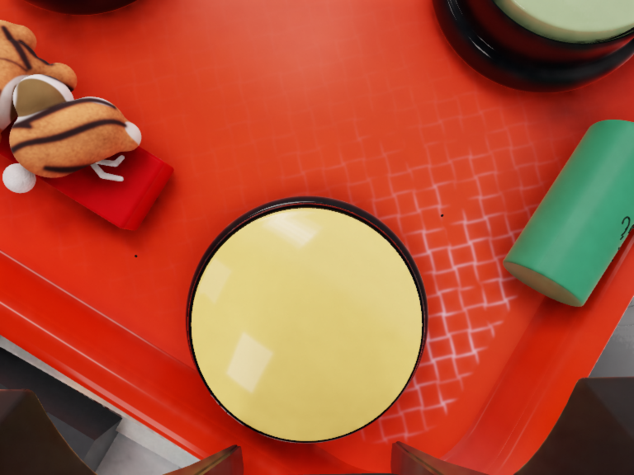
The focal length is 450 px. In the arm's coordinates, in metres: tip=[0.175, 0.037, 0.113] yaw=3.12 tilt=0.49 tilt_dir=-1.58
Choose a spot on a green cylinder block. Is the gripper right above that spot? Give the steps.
Green cylinder block: at (558, 256)
Spot straight below the gripper: (317, 429)
Error right in the picture ~ 0.079 m
Error up in the picture ~ 0.063 m
Picture right, in the arm's axes = (cos(yaw), sin(yaw)) = (cos(3.12), sin(3.12)) = (-1.000, 0.022)
Picture up, in the arm's axes = (-sin(yaw), cos(yaw)) = (-0.022, -1.000)
Move = error right * picture right + error up * picture up = 0.079 * (-1.000, 0.022) + 0.063 * (-0.022, -1.000) = (-0.080, -0.061) m
Target = tip + move = (0.175, 0.037) + (-0.080, -0.061) = (0.095, -0.024) m
Length of the move = sqrt((-0.080)**2 + (-0.061)**2) = 0.101 m
Lined up (within 0.02 m)? 0.101 >= 0.02, so no
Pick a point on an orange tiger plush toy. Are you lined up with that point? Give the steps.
Orange tiger plush toy: at (46, 115)
Spot straight below the gripper: (317, 429)
Error right in the picture ~ -0.084 m
Error up in the picture ~ 0.110 m
Picture right, in the arm's axes = (cos(yaw), sin(yaw)) = (cos(3.12), sin(3.12)) = (-1.000, 0.022)
Picture up, in the arm's axes = (-sin(yaw), cos(yaw)) = (-0.022, -1.000)
Move = error right * picture right + error up * picture up = -0.084 * (-1.000, 0.022) + 0.110 * (-0.022, -1.000) = (0.082, -0.112) m
Target = tip + move = (0.175, 0.037) + (0.082, -0.112) = (0.257, -0.075) m
Length of the move = sqrt(0.082**2 + (-0.112)**2) = 0.139 m
Lined up (within 0.02 m)? 0.139 >= 0.02, so no
